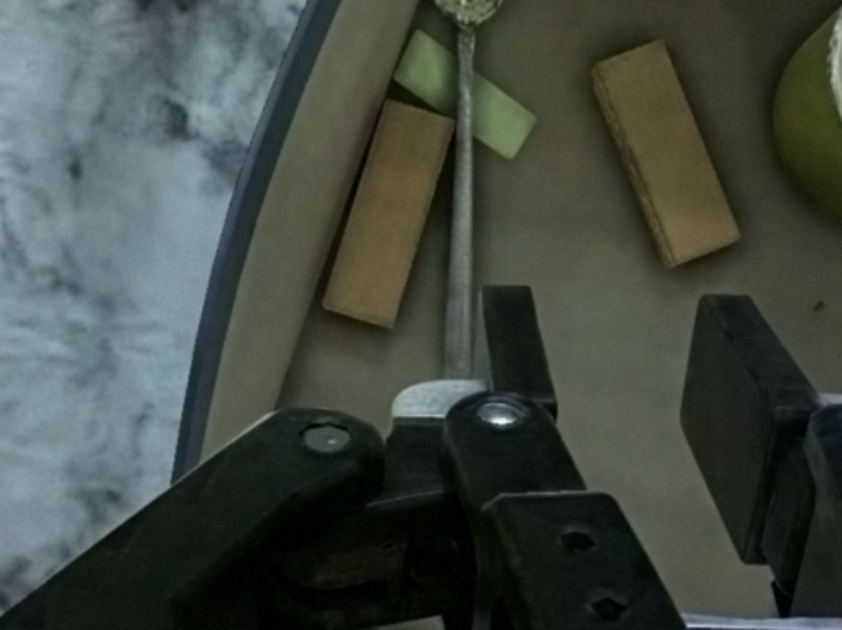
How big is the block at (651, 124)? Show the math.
True size ~ 7.6 cm
Edges: (623, 53), (704, 254)
Size in pixels = sqrt((704 - 623)**2 + (254 - 53)**2) = 217 px
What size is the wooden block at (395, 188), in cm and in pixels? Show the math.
True size ~ 7.6 cm
Edges: (356, 317), (420, 109)
Size in pixels = sqrt((420 - 356)**2 + (317 - 109)**2) = 218 px
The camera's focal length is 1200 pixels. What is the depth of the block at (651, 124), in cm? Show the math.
Distance from the camera = focal length * true size / size in pixels = 1200 * 7.6 / 217 = 42.0 cm
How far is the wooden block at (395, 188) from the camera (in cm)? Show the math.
Distance from the camera = focal length * true size / size in pixels = 1200 * 7.6 / 218 = 41.8 cm
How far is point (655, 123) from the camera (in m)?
0.419
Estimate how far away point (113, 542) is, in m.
0.102
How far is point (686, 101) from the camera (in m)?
0.420
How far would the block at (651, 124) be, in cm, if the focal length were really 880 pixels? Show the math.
Distance from the camera = focal length * true size / size in pixels = 880 * 7.6 / 217 = 30.8 cm
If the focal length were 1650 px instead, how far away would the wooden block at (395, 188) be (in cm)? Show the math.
Distance from the camera = focal length * true size / size in pixels = 1650 * 7.6 / 218 = 57.5 cm
